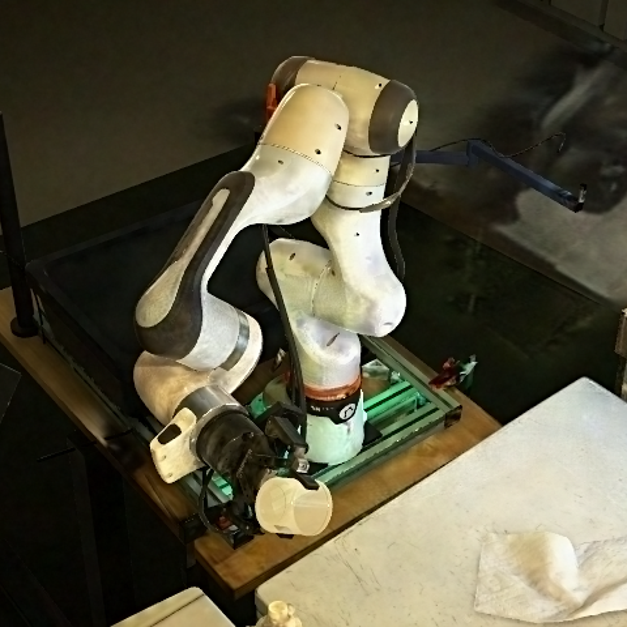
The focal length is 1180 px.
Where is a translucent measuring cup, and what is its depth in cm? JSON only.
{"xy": [273, 504], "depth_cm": 134.9}
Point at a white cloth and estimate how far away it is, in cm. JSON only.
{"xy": [524, 566], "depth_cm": 174.1}
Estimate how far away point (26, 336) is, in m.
2.288
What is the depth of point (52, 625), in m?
2.608
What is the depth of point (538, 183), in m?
2.311
